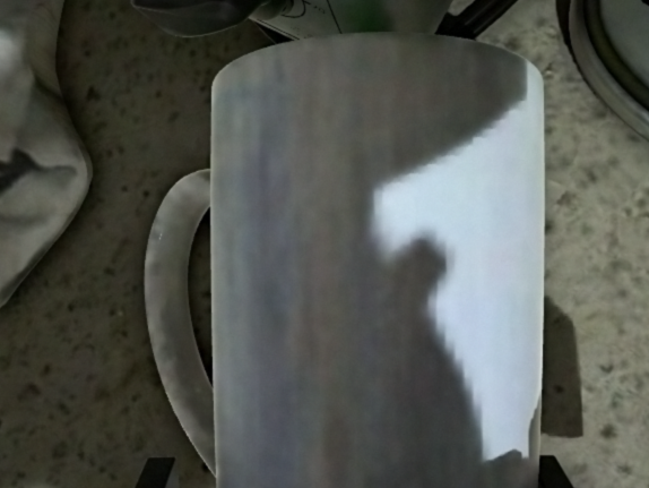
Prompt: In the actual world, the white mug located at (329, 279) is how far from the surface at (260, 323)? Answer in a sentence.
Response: Taking depth into account, the white mug located at (329, 279) and the surface at (260, 323) are 0.7 inches apart.

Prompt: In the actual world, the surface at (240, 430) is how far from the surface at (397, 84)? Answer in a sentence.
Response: Taking depth into account, the surface at (240, 430) and the surface at (397, 84) are 3.2 inches apart.

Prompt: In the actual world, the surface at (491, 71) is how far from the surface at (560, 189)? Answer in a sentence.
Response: Taking depth into account, the surface at (491, 71) and the surface at (560, 189) are 3.0 inches apart.

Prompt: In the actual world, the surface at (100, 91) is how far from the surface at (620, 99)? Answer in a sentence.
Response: Taking depth into account, the surface at (100, 91) and the surface at (620, 99) are 6.8 inches apart.

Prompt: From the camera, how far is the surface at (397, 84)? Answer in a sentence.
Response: The surface at (397, 84) lies at roughly 5.7 inches from the camera.

